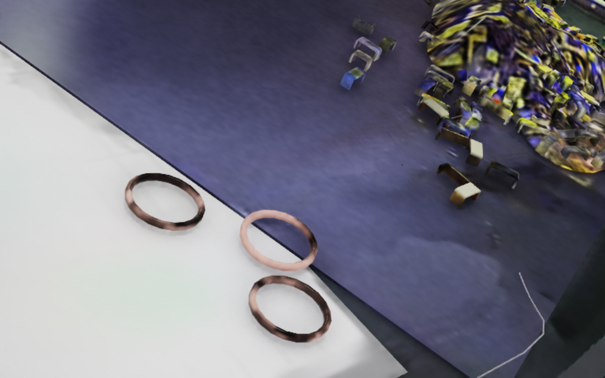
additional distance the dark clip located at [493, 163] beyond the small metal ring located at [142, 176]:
0.079 meters.
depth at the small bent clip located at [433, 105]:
0.383 meters.
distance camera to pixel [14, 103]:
0.296 meters.
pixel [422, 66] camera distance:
0.422 meters.
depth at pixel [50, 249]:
0.252 meters.
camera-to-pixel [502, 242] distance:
0.334 meters.
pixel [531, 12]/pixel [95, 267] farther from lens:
Pixel [531, 12].
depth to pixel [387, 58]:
0.416 meters.
